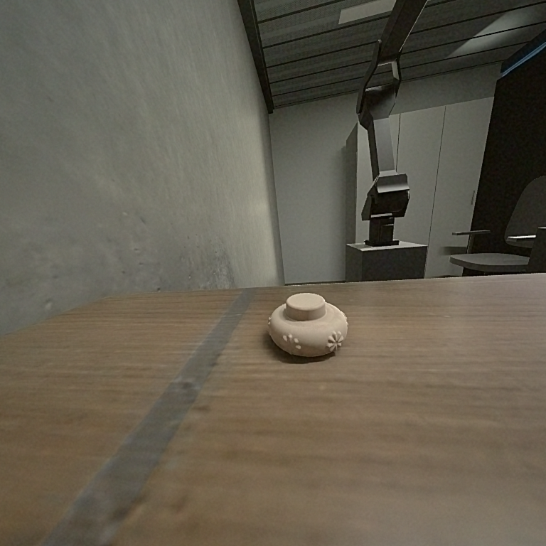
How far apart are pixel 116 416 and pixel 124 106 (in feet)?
1.595

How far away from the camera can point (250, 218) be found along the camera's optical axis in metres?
1.119

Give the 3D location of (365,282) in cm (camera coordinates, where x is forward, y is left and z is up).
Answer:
(21.0, -11.0, -1.1)

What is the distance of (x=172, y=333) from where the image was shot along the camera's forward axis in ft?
0.472

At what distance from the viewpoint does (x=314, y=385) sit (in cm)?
8.5

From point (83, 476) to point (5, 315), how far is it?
9.40 inches

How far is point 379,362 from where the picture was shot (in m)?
0.094

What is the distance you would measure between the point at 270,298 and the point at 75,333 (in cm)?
18.0

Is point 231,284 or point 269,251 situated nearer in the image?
point 231,284

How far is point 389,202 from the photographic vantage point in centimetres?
40.7

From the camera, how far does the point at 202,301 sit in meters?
0.205

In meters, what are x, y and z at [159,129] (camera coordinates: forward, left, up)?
(0.405, 0.260, 0.330)

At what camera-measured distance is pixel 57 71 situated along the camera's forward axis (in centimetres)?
23.3

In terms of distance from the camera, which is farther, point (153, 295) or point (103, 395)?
point (153, 295)

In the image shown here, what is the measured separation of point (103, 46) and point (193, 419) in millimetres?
550

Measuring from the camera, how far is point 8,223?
0.184 m

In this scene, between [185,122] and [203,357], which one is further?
[185,122]
